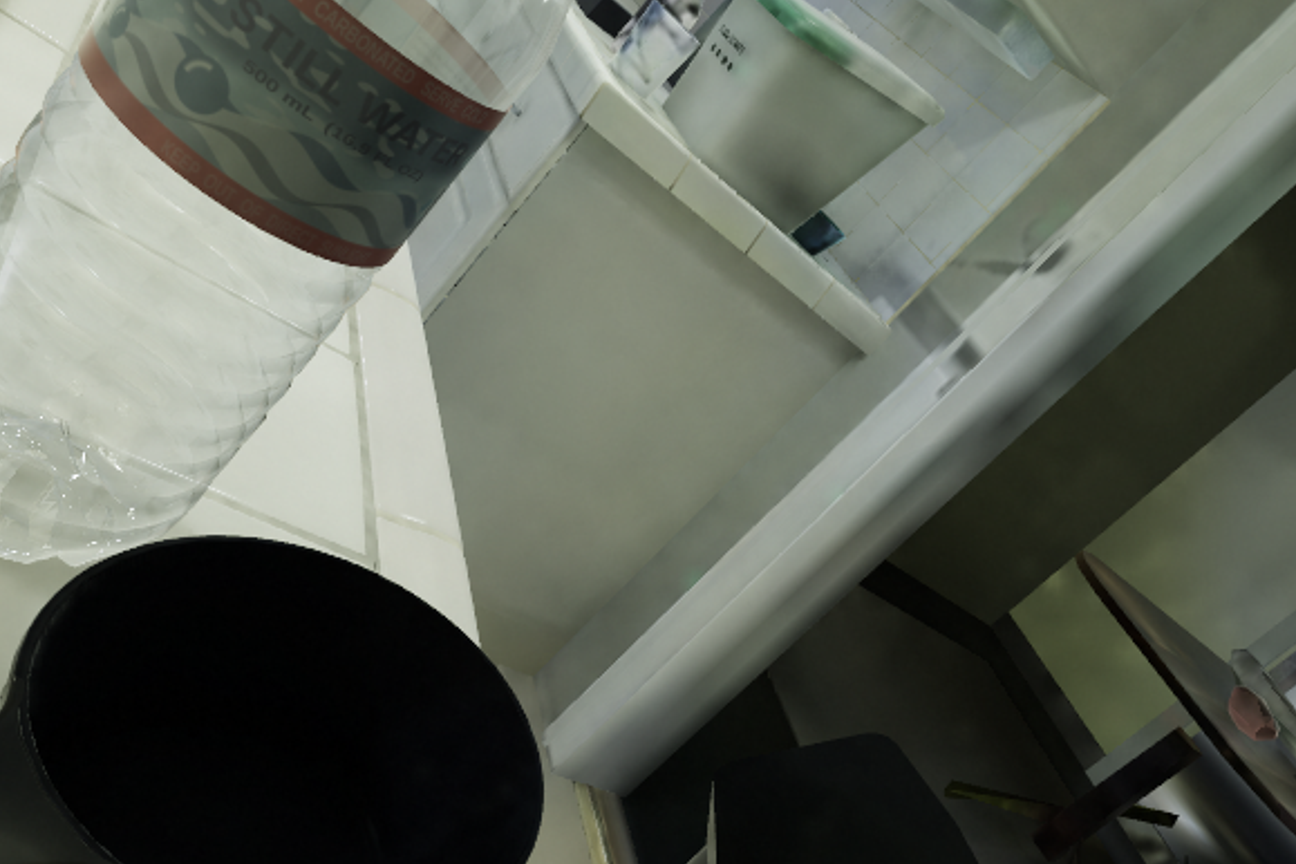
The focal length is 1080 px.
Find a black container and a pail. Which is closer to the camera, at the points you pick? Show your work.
Black container: at (359, 813), depth ~ 23.6 cm
Pail: at (777, 142), depth ~ 147.9 cm
Comparison: 23.6 < 147.9
Answer: black container
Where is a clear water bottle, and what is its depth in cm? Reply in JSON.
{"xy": [142, 294], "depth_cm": 18.8}
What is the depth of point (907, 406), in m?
1.634
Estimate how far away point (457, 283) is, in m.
1.492
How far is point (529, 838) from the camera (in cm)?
20.4
